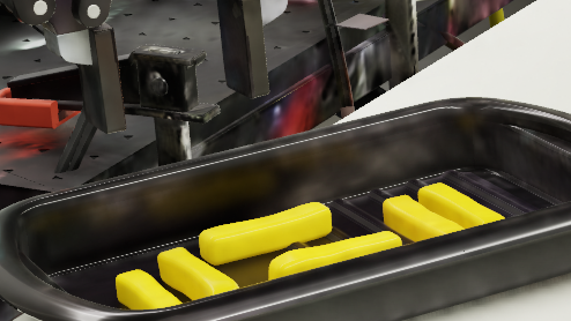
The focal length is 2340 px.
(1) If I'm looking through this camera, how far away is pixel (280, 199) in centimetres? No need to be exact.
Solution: Around 94 centimetres.
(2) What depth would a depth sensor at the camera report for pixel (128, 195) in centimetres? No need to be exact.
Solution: Around 91 centimetres.
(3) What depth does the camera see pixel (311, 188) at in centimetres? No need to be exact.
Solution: Around 95 centimetres.
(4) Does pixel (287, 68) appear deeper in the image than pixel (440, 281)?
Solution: Yes.
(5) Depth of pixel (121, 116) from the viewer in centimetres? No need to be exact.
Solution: Around 80 centimetres.
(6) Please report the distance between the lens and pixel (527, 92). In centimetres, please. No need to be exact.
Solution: Around 107 centimetres.
